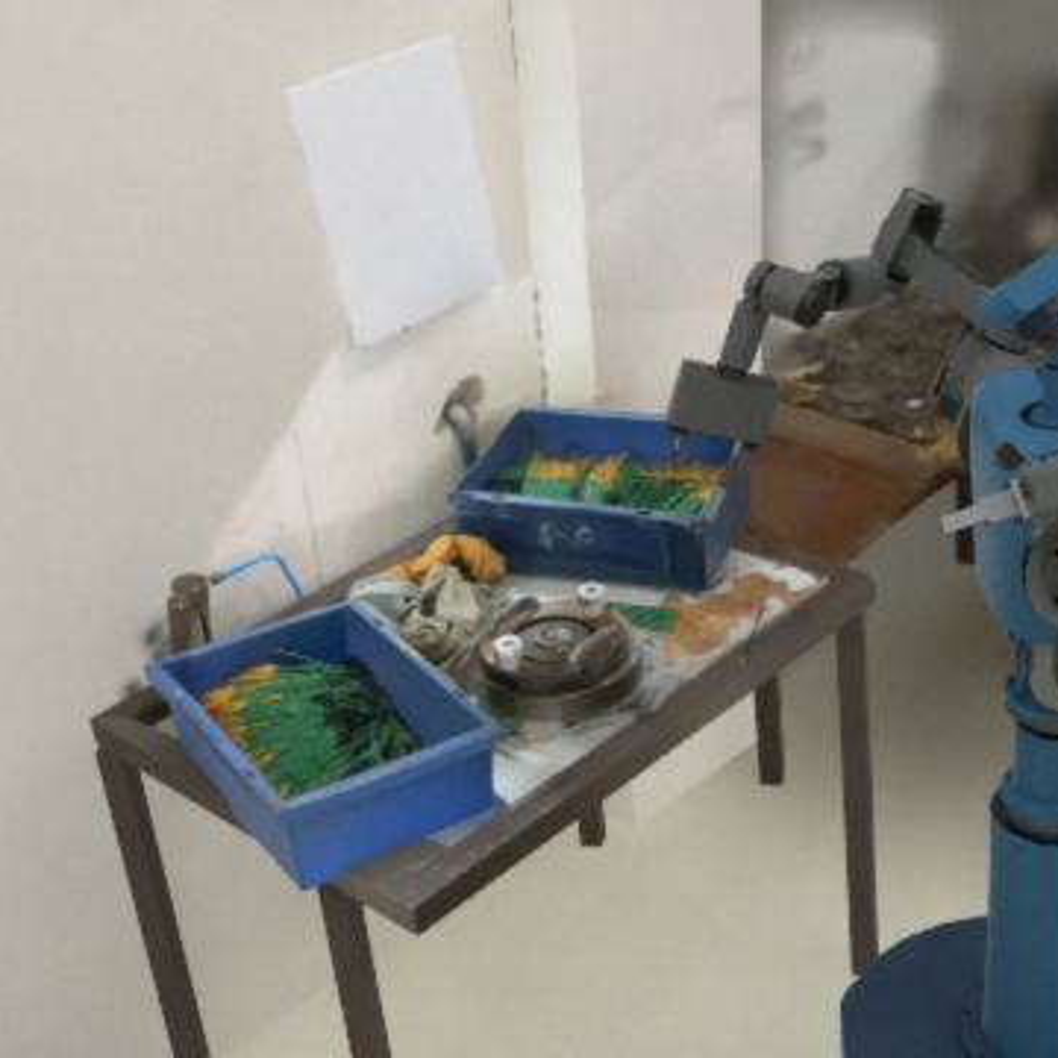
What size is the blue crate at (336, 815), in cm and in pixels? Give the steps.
True size ≈ 33.6 cm
Edges: (214, 783), (449, 678)
Size in pixels = √((449 − 214)² + (783 − 678)²) = 257 px
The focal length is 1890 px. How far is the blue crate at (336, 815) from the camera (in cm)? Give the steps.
Depth = focal length × true size / size in pixels = 1890 × 33.6 / 257 = 247.1 cm
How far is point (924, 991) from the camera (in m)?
2.69
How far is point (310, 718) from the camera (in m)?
2.54
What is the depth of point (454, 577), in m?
2.81
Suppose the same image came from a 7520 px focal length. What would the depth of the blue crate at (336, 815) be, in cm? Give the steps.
Depth = focal length × true size / size in pixels = 7520 × 33.6 / 257 = 983.2 cm
